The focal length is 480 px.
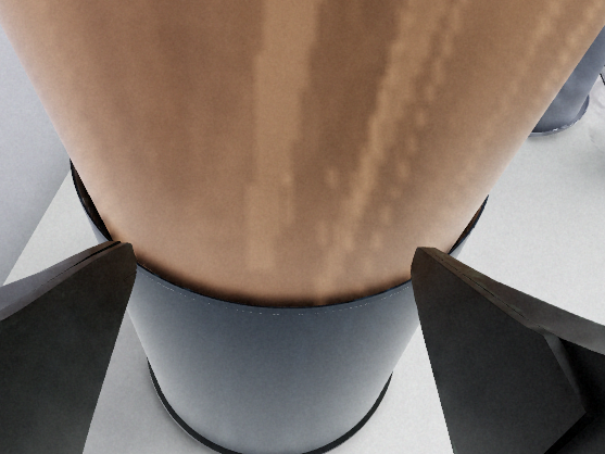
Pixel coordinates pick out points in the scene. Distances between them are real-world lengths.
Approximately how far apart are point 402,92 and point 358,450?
38.0cm

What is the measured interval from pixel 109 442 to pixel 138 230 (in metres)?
0.303

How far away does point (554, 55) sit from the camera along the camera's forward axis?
0.396ft

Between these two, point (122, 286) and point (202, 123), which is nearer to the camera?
point (202, 123)

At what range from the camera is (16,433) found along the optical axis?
89 millimetres

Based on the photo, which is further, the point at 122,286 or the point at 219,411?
the point at 219,411

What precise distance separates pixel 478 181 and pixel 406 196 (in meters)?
0.034

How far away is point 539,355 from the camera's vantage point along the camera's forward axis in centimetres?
8.6

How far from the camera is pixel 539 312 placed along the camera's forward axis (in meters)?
0.097

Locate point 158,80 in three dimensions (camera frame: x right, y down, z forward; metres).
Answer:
(-0.033, -0.033, 0.107)

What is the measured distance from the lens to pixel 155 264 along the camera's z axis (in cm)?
20.1

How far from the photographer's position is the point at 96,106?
12.6cm

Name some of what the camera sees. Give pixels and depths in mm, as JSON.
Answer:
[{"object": "blue bin", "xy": [301, 403], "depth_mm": 294}]

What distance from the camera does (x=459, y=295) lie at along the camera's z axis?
11.8 centimetres

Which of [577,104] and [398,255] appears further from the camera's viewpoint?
[577,104]

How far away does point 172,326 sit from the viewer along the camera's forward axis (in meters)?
0.235

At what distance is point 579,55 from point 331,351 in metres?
0.160

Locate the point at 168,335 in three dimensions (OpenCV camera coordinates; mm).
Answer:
(-69, 55, 248)
